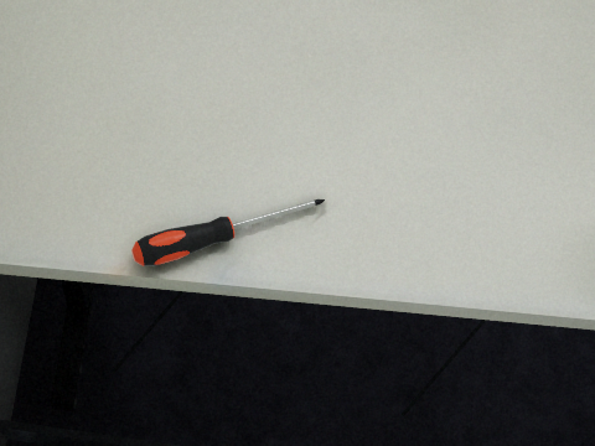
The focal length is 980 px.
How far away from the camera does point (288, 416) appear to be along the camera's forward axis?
1.582 m

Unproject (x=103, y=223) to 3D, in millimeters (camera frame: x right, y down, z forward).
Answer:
(-173, 1, 875)

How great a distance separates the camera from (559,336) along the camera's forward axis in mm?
1701

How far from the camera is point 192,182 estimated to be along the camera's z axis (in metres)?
0.904

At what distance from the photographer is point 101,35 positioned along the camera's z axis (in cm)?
96.3

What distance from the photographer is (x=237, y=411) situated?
1.576 metres

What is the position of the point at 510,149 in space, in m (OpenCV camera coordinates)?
(0.208, -0.072, 0.960)

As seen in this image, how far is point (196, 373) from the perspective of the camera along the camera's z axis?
62.84 inches

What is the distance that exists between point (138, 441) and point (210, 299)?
28.9 centimetres

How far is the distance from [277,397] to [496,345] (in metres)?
0.391

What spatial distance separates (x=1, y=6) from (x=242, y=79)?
0.248m

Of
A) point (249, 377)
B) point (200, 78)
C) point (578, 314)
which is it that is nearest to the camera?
point (578, 314)

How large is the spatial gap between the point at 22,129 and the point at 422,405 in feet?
3.051

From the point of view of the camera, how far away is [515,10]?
1.038 metres

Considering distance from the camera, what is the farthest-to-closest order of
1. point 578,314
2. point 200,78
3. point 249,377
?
point 249,377 > point 200,78 > point 578,314

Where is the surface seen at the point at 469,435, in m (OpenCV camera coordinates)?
(0.280, 0.347, 1.604)

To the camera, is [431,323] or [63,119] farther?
[431,323]

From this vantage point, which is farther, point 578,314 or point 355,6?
point 355,6

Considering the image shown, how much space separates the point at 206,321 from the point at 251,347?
8.7 centimetres

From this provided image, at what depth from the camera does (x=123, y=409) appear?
5.106 ft

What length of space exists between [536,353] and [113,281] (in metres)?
1.008

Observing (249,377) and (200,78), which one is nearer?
(200,78)

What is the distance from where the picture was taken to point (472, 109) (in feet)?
3.201
